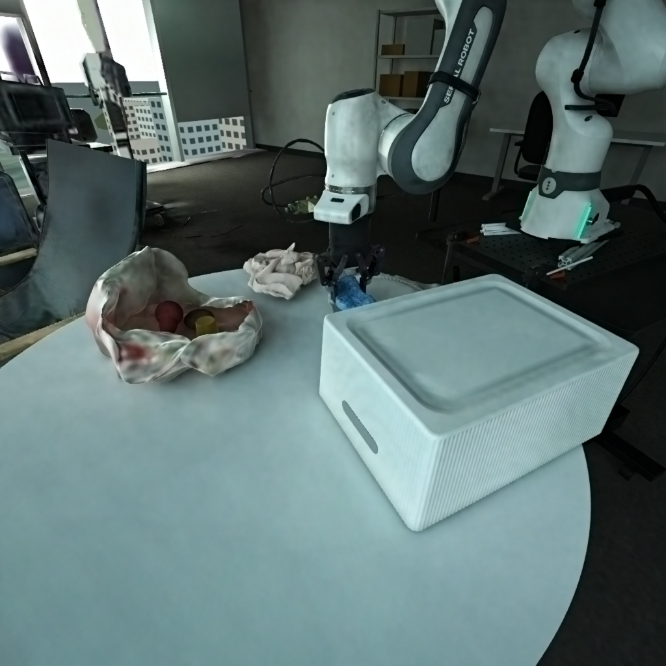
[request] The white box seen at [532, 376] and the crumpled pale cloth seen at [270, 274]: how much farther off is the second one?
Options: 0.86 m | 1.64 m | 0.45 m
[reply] 0.45 m
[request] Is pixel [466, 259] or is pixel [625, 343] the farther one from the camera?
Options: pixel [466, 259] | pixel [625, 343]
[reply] pixel [466, 259]
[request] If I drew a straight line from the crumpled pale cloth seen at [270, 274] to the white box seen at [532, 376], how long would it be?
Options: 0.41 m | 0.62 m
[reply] 0.62 m
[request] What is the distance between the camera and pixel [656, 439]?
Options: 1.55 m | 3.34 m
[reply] 1.55 m
